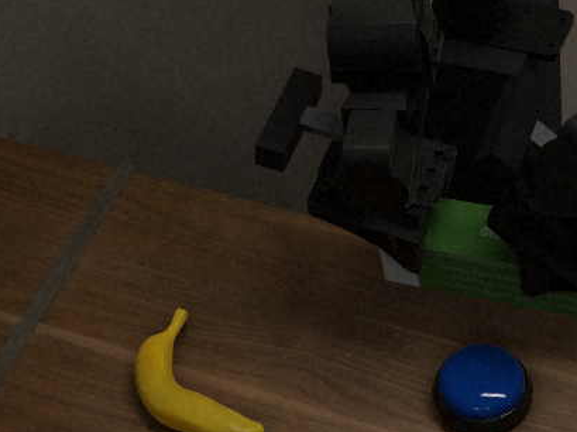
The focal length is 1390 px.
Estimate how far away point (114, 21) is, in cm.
178.0
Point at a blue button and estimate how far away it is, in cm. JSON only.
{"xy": [480, 393], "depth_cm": 118.6}
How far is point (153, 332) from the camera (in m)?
1.33
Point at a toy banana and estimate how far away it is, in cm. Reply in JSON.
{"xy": [199, 421], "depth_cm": 122.1}
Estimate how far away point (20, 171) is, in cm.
148.8
